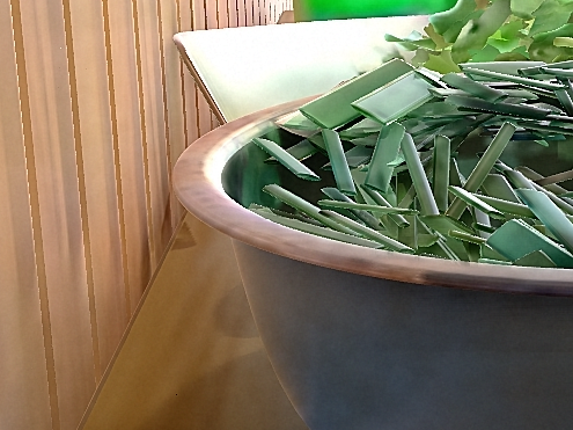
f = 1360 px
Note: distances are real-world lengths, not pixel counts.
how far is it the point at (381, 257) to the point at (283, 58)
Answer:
The distance is about 41.1cm.
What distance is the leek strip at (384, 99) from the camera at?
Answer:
Close to 38.0cm.
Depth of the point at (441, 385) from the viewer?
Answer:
Looks like 27.9cm.
